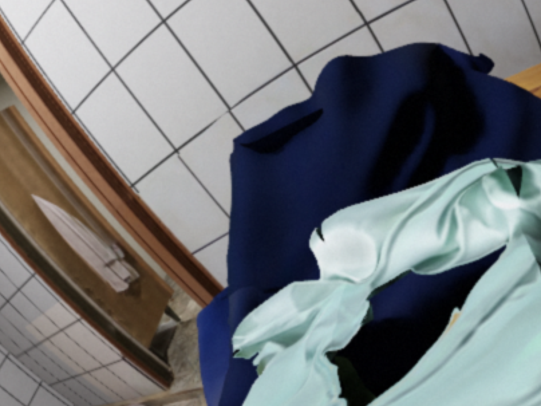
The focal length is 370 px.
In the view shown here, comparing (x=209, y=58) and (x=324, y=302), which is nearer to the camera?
(x=324, y=302)

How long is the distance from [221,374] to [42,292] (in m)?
1.639

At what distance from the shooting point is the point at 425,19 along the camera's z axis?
79.9cm

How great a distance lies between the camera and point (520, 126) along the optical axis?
0.279 metres

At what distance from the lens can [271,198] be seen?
351 mm

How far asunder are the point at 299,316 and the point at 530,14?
40.82 inches

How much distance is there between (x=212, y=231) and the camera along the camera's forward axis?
3.980 feet

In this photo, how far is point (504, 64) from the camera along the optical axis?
2.660ft

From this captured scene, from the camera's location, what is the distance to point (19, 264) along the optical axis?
1478 millimetres

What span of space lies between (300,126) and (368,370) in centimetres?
23.1

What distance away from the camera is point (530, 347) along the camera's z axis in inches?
2.96

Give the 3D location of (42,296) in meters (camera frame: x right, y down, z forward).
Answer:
(-1.170, 0.455, 1.568)

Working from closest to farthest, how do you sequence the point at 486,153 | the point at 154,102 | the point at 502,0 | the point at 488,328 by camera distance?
the point at 488,328
the point at 486,153
the point at 502,0
the point at 154,102

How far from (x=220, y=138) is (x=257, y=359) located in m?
0.885

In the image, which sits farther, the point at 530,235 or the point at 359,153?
the point at 359,153

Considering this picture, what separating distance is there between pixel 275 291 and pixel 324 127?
0.520 ft

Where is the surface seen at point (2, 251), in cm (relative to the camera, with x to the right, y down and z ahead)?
(-132.9, 21.5, 145.6)

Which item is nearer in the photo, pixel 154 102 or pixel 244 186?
pixel 244 186

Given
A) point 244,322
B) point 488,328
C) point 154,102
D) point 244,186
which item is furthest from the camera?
point 154,102

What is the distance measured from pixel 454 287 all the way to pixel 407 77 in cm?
18.0

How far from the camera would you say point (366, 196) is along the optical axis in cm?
31.4

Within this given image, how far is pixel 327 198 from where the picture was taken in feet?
1.067

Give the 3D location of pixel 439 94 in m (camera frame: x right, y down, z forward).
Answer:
(0.151, -0.100, 0.294)
